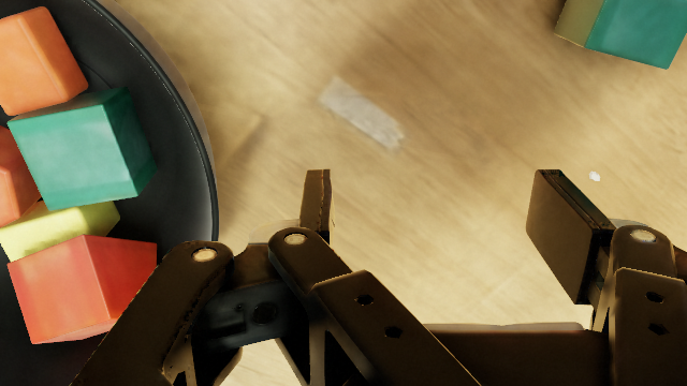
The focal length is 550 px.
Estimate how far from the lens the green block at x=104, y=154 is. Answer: ~20.8 centimeters
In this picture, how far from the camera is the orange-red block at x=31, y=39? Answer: ~19.4 centimeters
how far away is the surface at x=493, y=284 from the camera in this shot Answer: ~28.0 centimeters
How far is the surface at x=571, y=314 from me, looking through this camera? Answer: ~29.0 centimeters
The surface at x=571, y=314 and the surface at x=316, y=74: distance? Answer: ~18.4 centimeters
